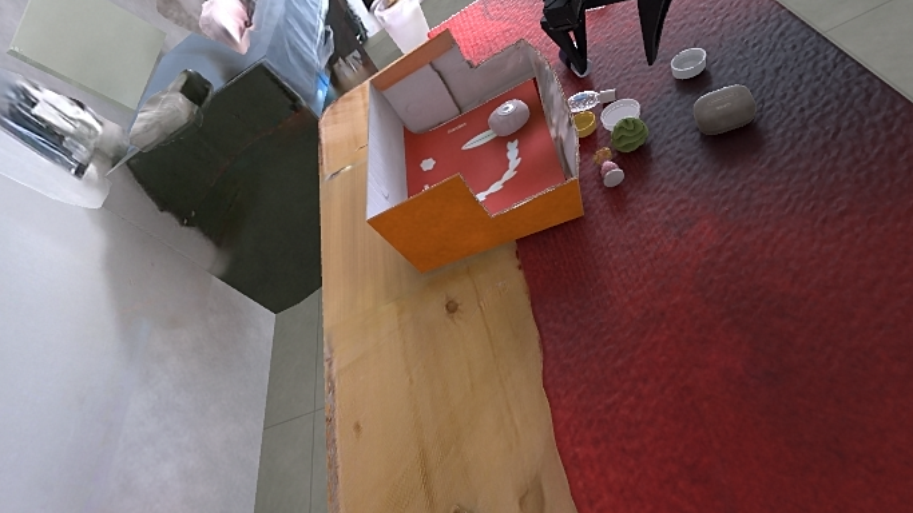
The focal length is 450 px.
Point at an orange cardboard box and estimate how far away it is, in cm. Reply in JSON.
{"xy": [411, 94], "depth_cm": 67.7}
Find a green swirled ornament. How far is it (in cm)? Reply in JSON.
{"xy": [631, 126], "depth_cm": 48.9}
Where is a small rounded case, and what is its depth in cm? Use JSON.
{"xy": [727, 102], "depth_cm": 45.2}
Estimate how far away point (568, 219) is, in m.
0.508
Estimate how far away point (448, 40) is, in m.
0.618
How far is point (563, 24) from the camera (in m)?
0.383
